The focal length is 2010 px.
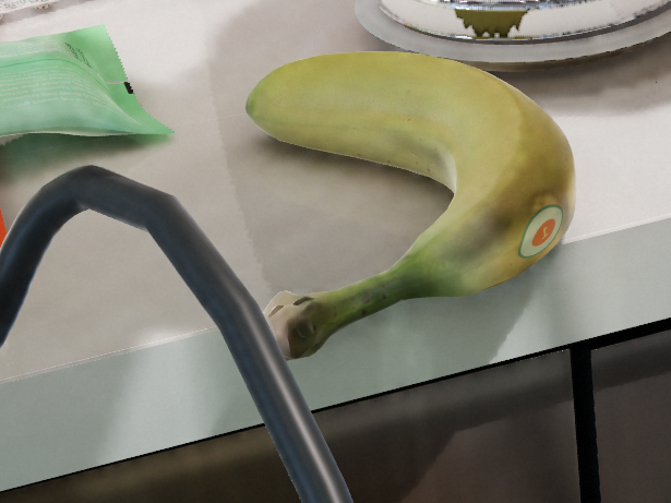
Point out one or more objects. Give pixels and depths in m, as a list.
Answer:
- yellow banana (363,114): 0.718 m

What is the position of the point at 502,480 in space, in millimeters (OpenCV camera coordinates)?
(59, 81, 710)

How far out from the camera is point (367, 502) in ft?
2.290

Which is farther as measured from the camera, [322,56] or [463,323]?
[322,56]

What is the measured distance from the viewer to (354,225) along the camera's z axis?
0.691m

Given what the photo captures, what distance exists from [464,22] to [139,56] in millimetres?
154

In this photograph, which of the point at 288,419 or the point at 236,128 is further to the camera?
the point at 236,128

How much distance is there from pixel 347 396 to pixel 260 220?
0.077 m

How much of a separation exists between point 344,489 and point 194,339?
1.394 feet

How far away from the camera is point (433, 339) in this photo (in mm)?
662

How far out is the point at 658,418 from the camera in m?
0.718

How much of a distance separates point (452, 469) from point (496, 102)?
0.426 feet

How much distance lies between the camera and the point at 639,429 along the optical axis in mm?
718

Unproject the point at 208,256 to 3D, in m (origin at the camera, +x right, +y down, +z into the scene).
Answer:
(-0.014, 0.001, 0.228)

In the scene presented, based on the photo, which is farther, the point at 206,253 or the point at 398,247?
the point at 398,247

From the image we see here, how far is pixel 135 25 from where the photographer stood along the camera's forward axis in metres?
0.888

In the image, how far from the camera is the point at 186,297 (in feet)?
2.163

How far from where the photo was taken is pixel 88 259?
27.24 inches
